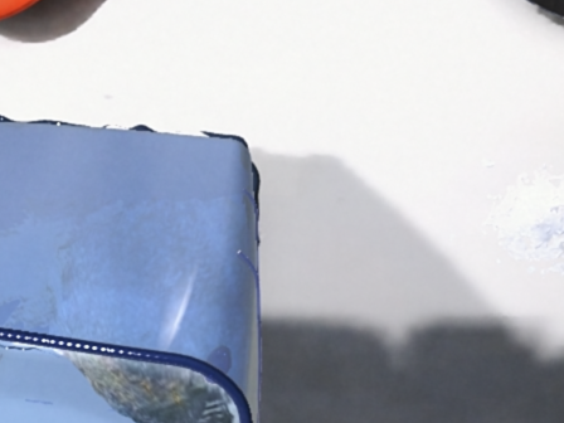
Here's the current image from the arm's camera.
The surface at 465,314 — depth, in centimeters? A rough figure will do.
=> Roughly 20 cm from the viewpoint.
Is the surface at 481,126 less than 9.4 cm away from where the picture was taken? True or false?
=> False
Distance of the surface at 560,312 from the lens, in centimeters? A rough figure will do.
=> It's about 20 cm away.
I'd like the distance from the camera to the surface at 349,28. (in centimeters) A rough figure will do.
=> Maybe 18 cm.
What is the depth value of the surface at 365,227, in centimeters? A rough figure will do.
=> It's about 20 cm away.
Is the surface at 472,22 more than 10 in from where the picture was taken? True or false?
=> False
